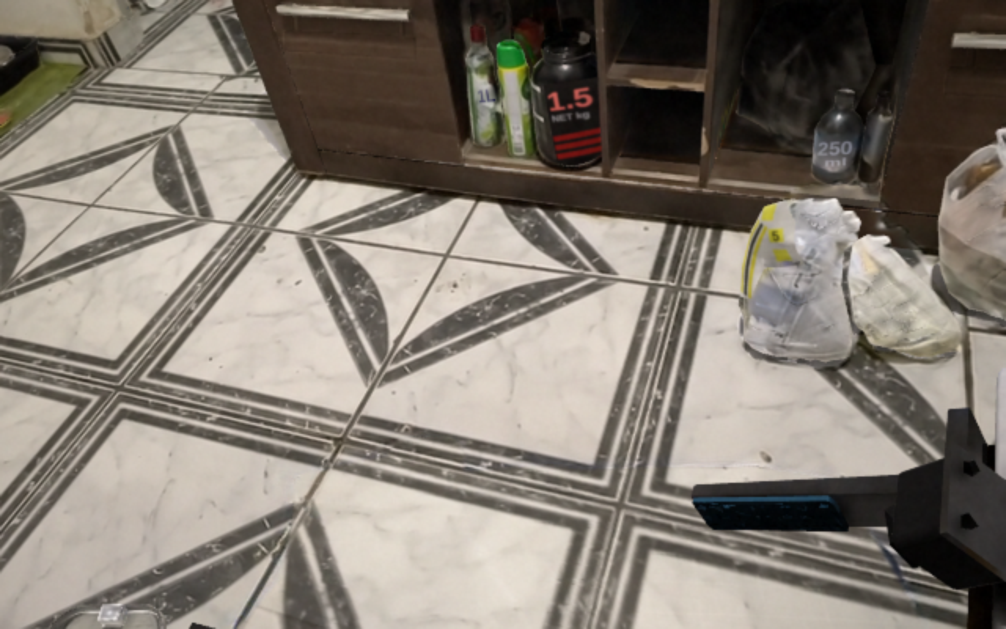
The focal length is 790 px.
What's the actual width of the printed shopping bag at pixel (797, 321) in m? Number only. -> 0.14
how long the small clear bottle at pixel (840, 167) in real life
[m] Number only. -> 0.17
The length of the cream shopping bag at pixel (912, 316) is what in m? Number only. -> 0.20
